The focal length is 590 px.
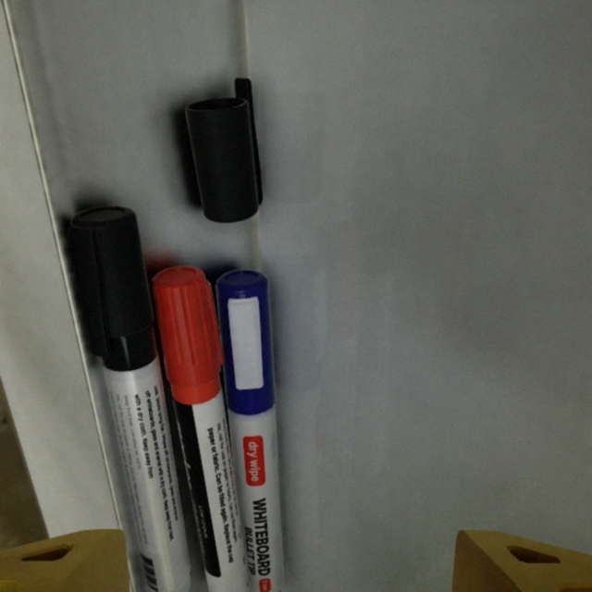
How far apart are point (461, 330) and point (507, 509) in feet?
0.138

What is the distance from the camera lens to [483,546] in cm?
8.0

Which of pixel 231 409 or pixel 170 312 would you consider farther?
pixel 231 409

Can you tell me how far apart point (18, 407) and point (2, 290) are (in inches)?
10.92

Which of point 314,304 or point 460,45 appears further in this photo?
point 314,304

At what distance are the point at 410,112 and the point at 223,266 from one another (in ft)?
0.266

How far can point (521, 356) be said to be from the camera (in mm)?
116

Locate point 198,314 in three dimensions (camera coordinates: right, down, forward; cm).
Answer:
(-2.7, 0.5, 16.3)

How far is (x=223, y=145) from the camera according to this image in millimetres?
150

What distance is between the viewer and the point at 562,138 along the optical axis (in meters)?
0.097

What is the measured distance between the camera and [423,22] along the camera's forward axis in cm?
11.2

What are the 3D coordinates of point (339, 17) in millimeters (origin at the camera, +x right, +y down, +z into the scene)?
(10, -61, 128)

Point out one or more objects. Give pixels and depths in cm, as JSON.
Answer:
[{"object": "red cap", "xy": [170, 287], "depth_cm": 15.7}, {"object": "black cap", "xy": [115, 312], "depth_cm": 14.8}, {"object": "whiteboard marker", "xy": [157, 534], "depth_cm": 18.3}]

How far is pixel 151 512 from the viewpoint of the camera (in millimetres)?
179

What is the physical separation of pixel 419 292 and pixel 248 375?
68 mm

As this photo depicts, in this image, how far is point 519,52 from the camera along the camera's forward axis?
0.324 feet

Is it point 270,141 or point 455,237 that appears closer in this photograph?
point 455,237

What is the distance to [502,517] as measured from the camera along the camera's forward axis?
134 mm
